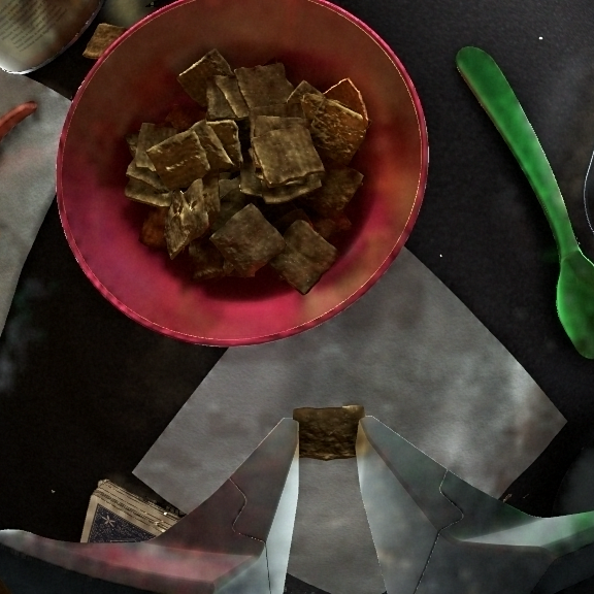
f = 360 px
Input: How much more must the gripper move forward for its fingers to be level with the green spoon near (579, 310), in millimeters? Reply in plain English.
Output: 51 mm or so.
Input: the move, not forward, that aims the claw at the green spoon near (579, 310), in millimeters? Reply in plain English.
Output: 131 mm right and 20 mm up.
